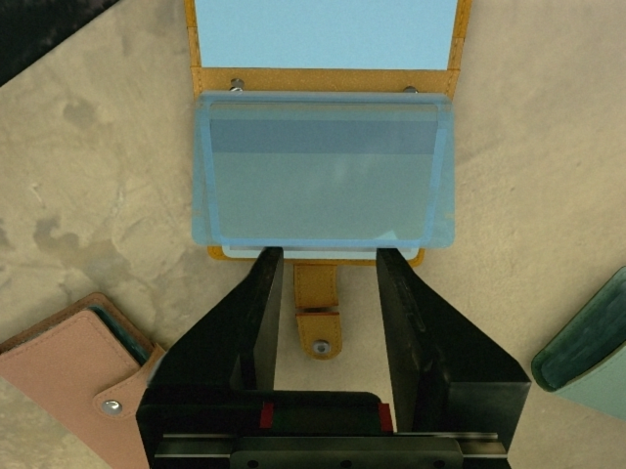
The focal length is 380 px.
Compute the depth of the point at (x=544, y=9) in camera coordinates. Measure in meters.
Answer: 0.141 m.
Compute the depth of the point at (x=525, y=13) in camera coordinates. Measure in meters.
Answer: 0.142 m.
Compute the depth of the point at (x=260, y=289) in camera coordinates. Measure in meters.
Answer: 0.133 m.
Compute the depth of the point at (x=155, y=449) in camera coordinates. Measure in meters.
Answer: 0.097 m.
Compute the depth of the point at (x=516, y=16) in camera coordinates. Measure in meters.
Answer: 0.142 m.
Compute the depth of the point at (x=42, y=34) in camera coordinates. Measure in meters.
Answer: 0.155 m.
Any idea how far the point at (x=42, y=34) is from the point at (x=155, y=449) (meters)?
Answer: 0.164 m.
